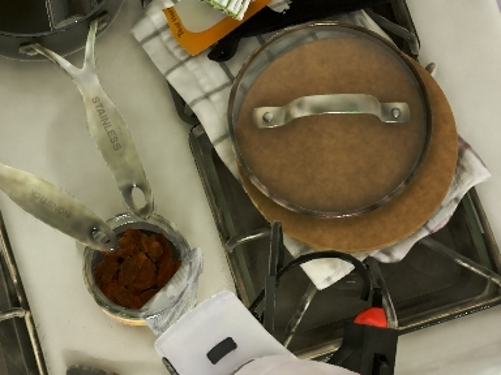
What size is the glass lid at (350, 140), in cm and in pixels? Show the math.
True span ≈ 16.4 cm
Edges: (258, 48), (401, 191)
Span in the image = √((401 − 258)² + (191 − 48)²) = 202 px
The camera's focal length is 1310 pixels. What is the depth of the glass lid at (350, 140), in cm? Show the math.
Distance = focal length × true span / span in the image = 1310 × 16.4 / 202 = 106.4 cm
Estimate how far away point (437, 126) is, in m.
1.062
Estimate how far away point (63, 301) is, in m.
1.079
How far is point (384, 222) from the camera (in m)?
1.044
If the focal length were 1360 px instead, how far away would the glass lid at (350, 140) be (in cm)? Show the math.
Distance = focal length × true span / span in the image = 1360 × 16.4 / 202 = 110.4 cm
